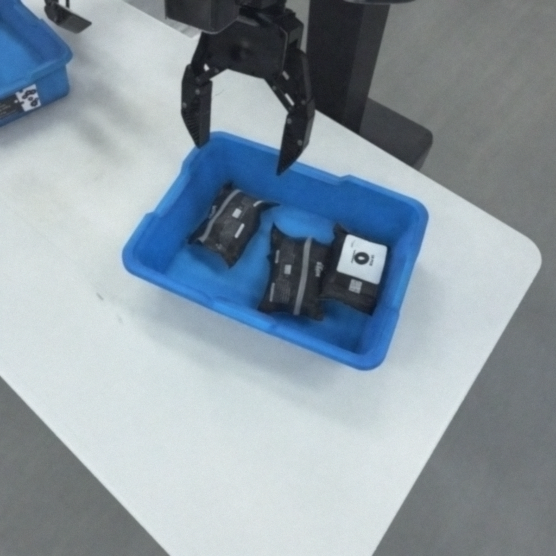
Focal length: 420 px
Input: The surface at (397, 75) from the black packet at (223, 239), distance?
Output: About 68.6 inches.
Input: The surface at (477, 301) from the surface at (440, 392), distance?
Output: About 5.5 inches.
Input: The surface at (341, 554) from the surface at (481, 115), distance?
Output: About 74.4 inches.
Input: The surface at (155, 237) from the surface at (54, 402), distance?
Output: About 8.8 inches.
